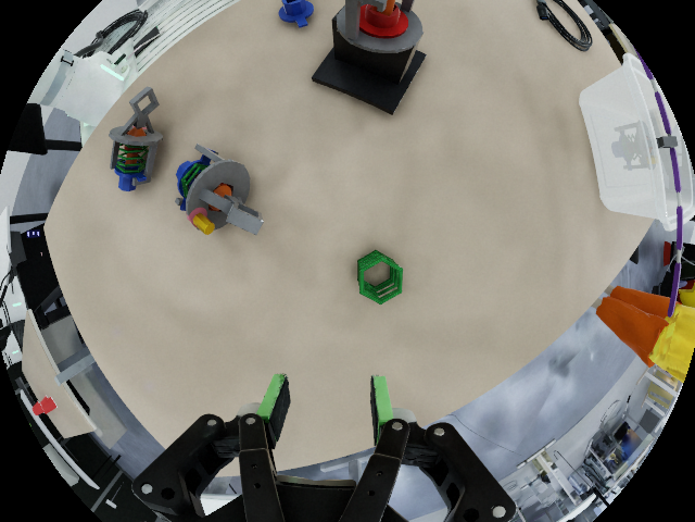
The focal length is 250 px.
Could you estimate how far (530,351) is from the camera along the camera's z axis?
0.793 ft

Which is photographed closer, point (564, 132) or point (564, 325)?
point (564, 132)

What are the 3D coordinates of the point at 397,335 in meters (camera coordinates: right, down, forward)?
(0.050, 0.074, 0.234)

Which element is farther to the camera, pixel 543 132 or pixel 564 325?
pixel 564 325

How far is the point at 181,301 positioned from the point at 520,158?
1.314 feet

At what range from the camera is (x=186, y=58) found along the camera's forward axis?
0.18m

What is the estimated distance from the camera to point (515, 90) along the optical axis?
0.615ft

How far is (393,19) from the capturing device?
0.11 metres

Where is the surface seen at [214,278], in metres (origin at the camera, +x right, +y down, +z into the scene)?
(-0.134, 0.018, 0.224)

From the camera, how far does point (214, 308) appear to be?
22.9 cm

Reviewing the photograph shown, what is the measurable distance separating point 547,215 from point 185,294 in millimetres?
414

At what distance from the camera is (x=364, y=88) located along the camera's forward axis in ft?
0.61

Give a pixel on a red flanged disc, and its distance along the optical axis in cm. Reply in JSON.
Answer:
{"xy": [393, 26], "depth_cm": 11.6}

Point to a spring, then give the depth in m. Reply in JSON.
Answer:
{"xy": [399, 281], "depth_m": 0.181}

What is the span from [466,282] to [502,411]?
71.05 inches

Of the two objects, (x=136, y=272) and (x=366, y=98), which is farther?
(x=136, y=272)

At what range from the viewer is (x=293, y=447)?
26.5 cm

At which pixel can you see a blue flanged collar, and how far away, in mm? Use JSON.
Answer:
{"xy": [126, 183], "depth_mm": 182}

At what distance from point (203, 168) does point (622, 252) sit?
1.897ft

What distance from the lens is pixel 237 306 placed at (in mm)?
228
